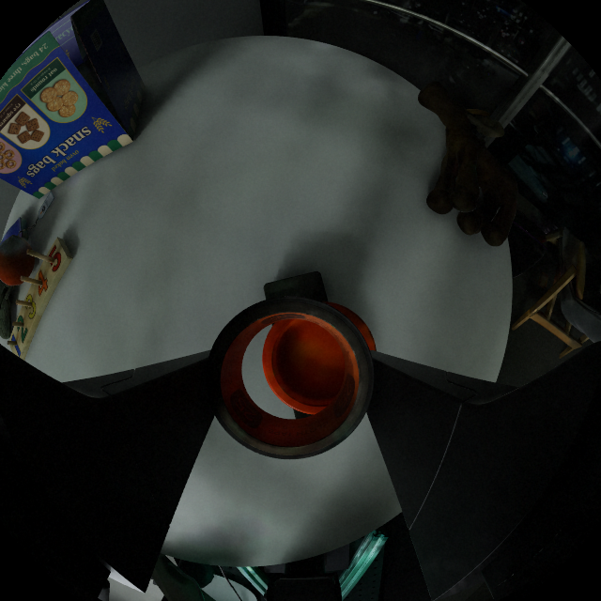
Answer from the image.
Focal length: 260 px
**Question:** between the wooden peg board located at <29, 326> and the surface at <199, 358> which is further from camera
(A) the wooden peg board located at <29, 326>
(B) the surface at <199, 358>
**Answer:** (A)

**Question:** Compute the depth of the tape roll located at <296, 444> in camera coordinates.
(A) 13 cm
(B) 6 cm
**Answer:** (B)

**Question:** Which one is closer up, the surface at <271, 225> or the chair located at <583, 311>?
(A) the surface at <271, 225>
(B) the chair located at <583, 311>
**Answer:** (A)

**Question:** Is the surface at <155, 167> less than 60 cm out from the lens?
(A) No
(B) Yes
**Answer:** (B)

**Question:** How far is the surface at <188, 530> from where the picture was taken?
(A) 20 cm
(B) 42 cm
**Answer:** (A)

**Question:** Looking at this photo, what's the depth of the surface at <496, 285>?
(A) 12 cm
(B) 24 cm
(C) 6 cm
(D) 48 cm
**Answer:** (B)

